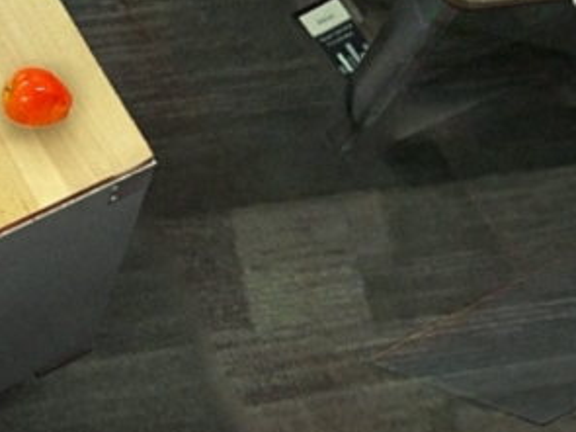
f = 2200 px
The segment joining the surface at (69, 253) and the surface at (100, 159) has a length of 0.2 m.
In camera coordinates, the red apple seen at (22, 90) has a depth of 2.7 m.
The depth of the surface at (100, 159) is 2.8 m.
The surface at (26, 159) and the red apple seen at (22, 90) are 0.1 m apart.
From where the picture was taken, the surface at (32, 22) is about 2.9 m away.
